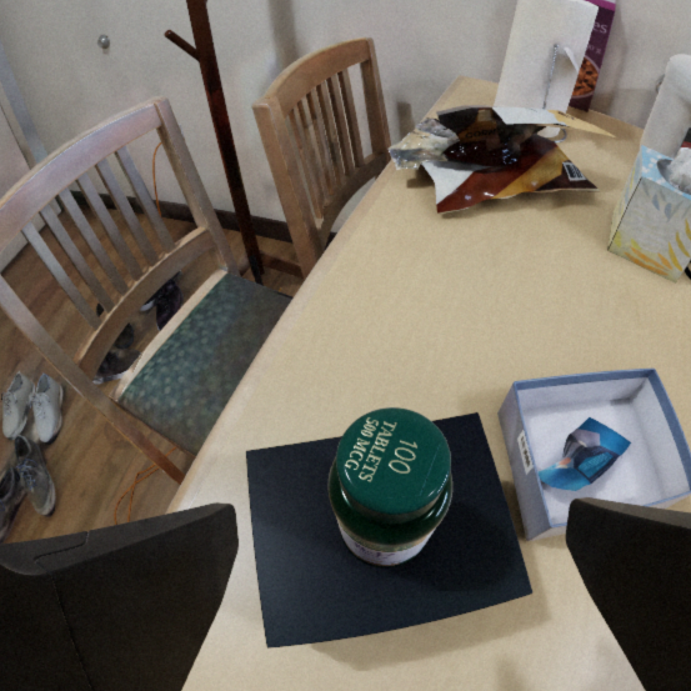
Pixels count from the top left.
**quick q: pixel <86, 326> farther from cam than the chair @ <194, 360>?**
yes

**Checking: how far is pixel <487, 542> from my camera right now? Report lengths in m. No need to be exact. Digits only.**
0.22

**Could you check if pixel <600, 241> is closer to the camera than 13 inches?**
no

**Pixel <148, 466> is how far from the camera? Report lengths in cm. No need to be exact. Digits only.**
118

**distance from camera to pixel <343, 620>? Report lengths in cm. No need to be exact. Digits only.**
20

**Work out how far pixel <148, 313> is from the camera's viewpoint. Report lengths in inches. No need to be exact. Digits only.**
61

